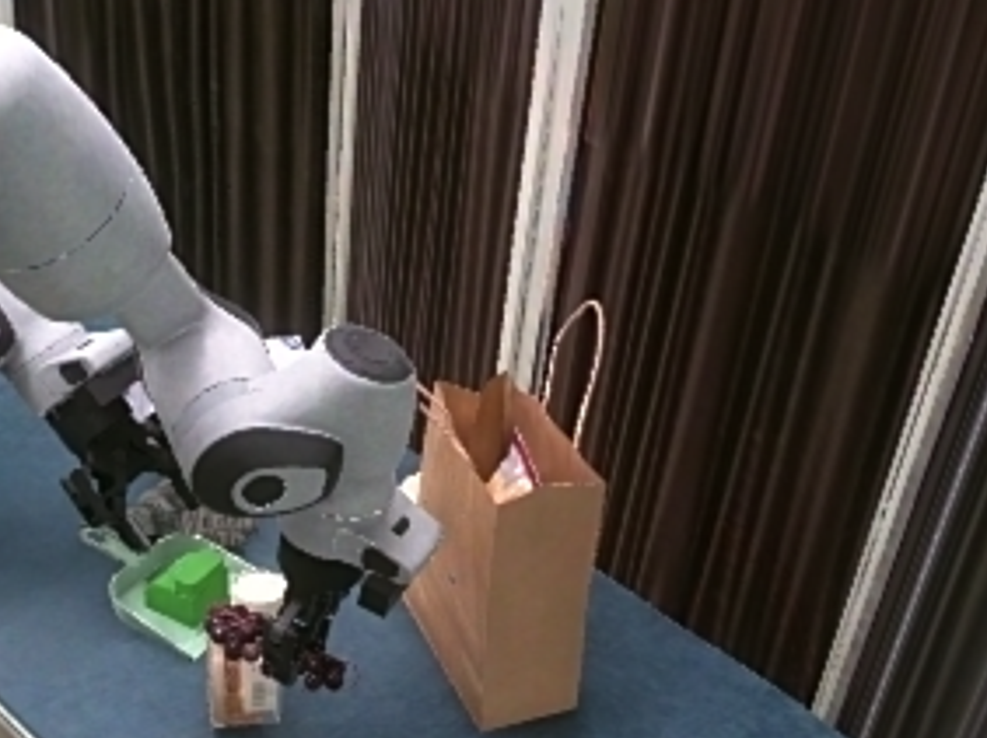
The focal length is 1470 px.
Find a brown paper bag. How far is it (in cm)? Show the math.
Location: (516, 571)
Edges: (491, 730), (514, 385)
Size in pixels = √((514 - 491)² + (730 - 385)²) = 346 px
Actual size ≈ 33.1 cm
Distance = focal length · actual size / size in pixels = 1470 · 33.1 / 346 = 140.6 cm
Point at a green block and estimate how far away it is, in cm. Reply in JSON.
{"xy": [176, 585], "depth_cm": 145.7}
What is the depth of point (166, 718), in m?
1.383
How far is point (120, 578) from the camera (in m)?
1.499
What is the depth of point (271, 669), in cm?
128.1
